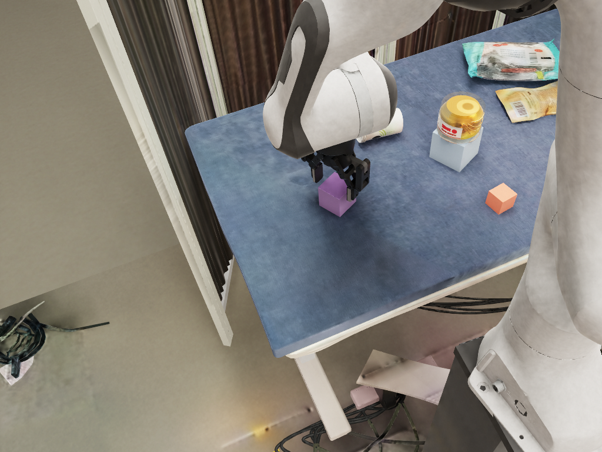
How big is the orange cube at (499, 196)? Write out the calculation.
Physical size ≈ 5.3 cm
Edges: (490, 189), (511, 207)
Size in pixels = √((511 - 490)² + (207 - 189)²) = 28 px
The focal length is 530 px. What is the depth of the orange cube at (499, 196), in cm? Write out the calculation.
Distance from the camera = focal length · physical size / size in pixels = 530 · 5.3 / 28 = 100.3 cm
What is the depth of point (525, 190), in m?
1.00
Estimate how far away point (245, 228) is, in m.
1.00
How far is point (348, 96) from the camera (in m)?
0.68
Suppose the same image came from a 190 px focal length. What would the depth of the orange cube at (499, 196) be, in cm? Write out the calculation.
Distance from the camera = focal length · physical size / size in pixels = 190 · 5.3 / 28 = 36.0 cm
